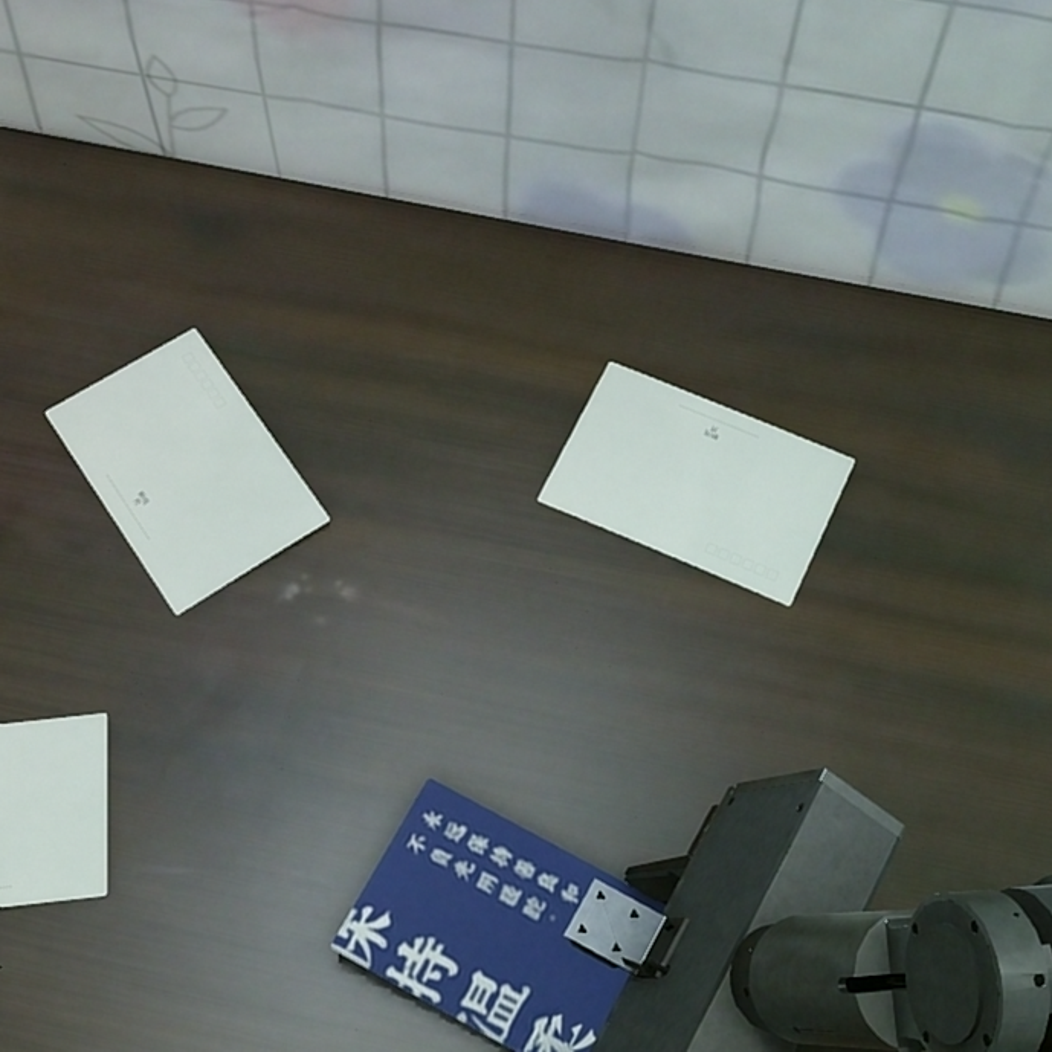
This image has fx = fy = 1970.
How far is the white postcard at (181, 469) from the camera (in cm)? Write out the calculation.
True span ≈ 9.2 cm
Edges: (111, 515), (259, 419)
Span in the image = √((259 − 111)² + (515 − 419)²) = 176 px
Distance from the camera = focal length × true span ÷ span in the image = 1970 × 9.2 ÷ 176 = 103.0 cm
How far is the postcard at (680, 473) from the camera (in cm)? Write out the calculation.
True span ≈ 14.3 cm
Edges: (574, 429), (822, 533)
Span in the image = √((822 − 574)² + (533 − 429)²) = 269 px
Distance from the camera = focal length × true span ÷ span in the image = 1970 × 14.3 ÷ 269 = 104.7 cm
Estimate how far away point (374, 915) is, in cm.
92.2
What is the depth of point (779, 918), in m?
0.76
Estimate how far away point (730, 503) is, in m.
1.03
